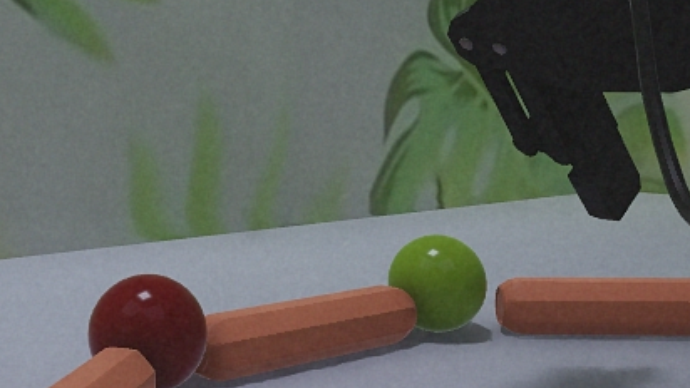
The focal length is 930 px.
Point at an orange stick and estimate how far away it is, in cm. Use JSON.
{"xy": [242, 340], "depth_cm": 27.1}
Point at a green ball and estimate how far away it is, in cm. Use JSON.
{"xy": [447, 303], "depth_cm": 31.1}
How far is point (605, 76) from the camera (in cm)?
22.6
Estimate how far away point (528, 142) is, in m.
0.270
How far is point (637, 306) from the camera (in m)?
0.315
